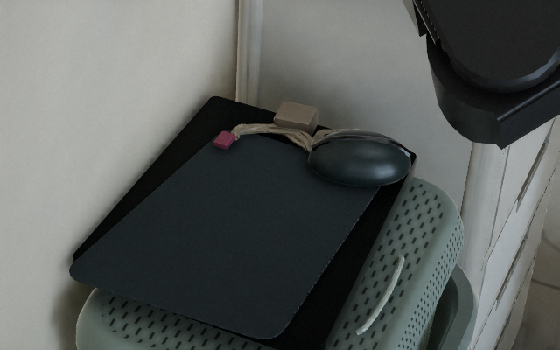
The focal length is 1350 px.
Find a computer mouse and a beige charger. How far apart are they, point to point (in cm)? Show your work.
Computer mouse: pixel (365, 154), depth: about 127.1 cm
Beige charger: pixel (300, 125), depth: about 132.7 cm
Gap in the image plane: about 6.7 cm
Depth gap = 132.7 - 127.1 = 5.6 cm
Distance = sqrt(gap in the image plane^2 + depth gap^2) = sqrt(6.7^2 + 5.6^2) = 8.7 cm
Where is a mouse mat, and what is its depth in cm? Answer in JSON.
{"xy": [241, 258], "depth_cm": 119.8}
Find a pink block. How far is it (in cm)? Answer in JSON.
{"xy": [224, 136], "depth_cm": 132.2}
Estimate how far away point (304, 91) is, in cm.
141.6
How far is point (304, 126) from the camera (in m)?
1.33
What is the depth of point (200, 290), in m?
1.16
